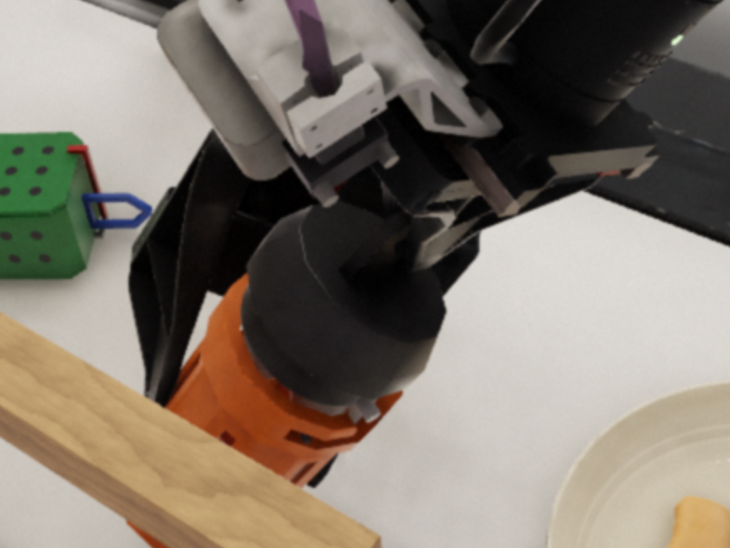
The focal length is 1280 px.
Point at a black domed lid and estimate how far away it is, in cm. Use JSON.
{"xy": [321, 309], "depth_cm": 42.3}
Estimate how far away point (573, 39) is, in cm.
32.7
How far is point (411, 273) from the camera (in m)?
0.46
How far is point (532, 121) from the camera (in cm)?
33.5
